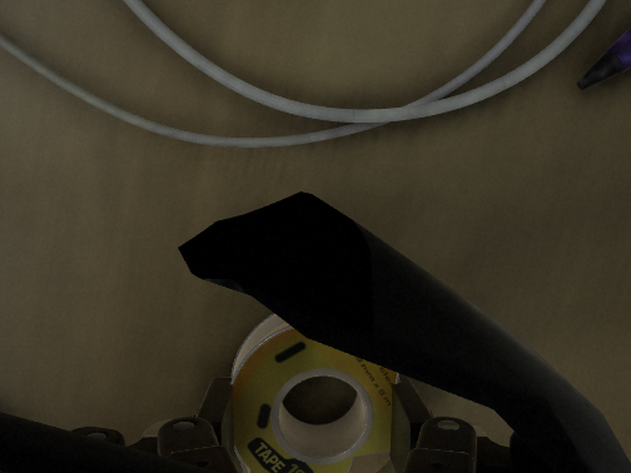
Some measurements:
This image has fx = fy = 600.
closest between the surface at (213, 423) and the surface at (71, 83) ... surface at (213, 423)
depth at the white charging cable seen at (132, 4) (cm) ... 16
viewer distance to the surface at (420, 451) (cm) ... 11
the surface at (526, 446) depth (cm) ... 13
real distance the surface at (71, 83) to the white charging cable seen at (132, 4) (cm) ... 3
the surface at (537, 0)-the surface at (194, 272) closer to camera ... surface at (194, 272)
